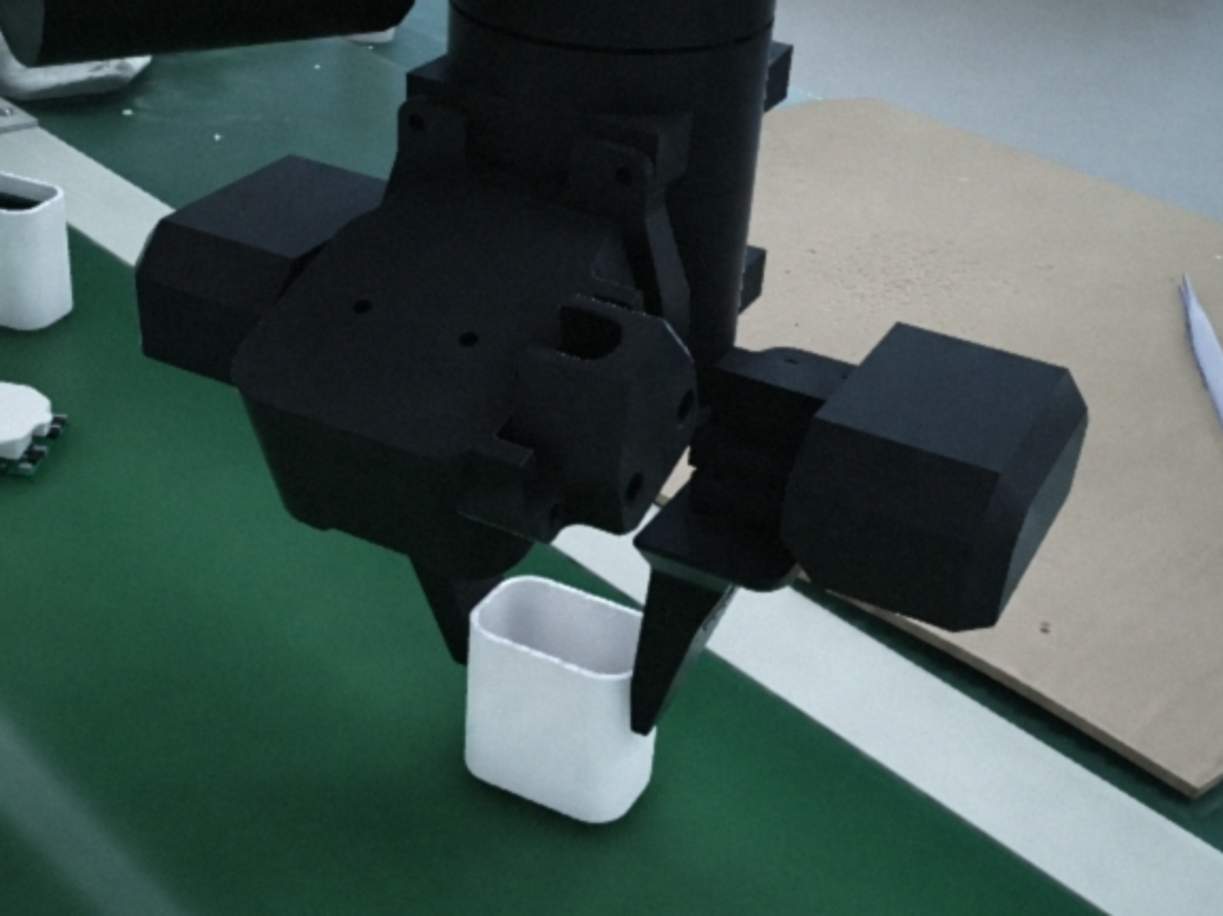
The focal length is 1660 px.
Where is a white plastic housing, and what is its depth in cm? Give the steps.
Position in the image: (568, 656)
Opposite edges: (557, 810), (565, 586)
Apparent span = sqrt((565 - 557)^2 + (810 - 586)^2) = 224 px
Physical span: about 5.1 cm
Distance = focal length * physical span / apparent span = 1660 * 5.1 / 224 = 37.8 cm
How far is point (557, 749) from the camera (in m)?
0.372
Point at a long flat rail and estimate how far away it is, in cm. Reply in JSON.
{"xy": [1192, 881], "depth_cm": 38.4}
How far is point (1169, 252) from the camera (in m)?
0.698
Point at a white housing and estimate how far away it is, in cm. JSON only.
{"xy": [1, 248], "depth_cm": 53.7}
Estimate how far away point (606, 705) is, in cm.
36.0
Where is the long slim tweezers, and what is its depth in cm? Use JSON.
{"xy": [1211, 350], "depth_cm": 61.2}
